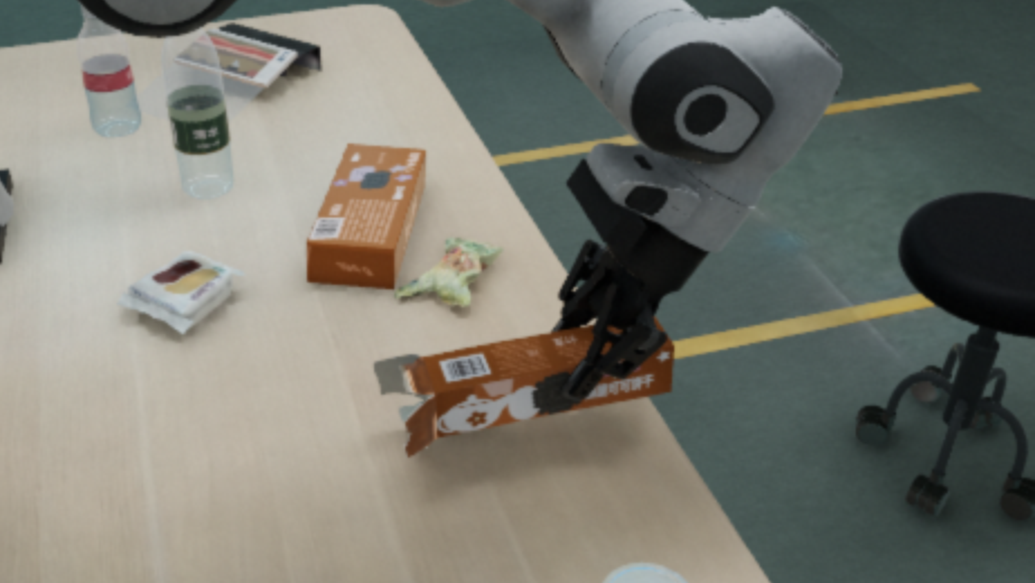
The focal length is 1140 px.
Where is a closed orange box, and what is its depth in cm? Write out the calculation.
Pixel: (368, 220)
Endpoints: (322, 202), (411, 229)
Apparent span = √((411 - 322)² + (229 - 202)²) = 93 px
Physical span ≈ 10.0 cm
Depth = focal length × physical span / apparent span = 1140 × 10.0 / 93 = 122.6 cm
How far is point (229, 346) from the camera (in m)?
1.115
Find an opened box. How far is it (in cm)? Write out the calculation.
Pixel: (458, 406)
Endpoints: (519, 339), (538, 416)
Apparent span = √((538 - 519)² + (416 - 339)²) = 79 px
Physical span ≈ 6.8 cm
Depth = focal length × physical span / apparent span = 1140 × 6.8 / 79 = 98.1 cm
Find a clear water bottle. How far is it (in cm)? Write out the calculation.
Pixel: (198, 178)
Endpoints: (169, 118), (226, 110)
Apparent span = √((226 - 169)² + (118 - 110)²) = 58 px
Physical span ≈ 6.3 cm
Depth = focal length × physical span / apparent span = 1140 × 6.3 / 58 = 123.8 cm
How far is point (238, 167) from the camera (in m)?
1.396
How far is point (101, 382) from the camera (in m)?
1.072
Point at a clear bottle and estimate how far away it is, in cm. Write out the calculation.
Pixel: (122, 119)
Endpoints: (82, 81), (131, 72)
Apparent span = √((131 - 82)² + (81 - 72)²) = 50 px
Physical span ≈ 6.0 cm
Depth = focal length × physical span / apparent span = 1140 × 6.0 / 50 = 136.8 cm
